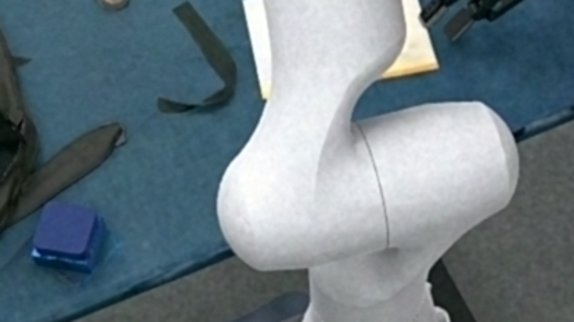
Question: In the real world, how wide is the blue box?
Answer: 0.07 m

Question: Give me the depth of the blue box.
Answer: 1.47 m

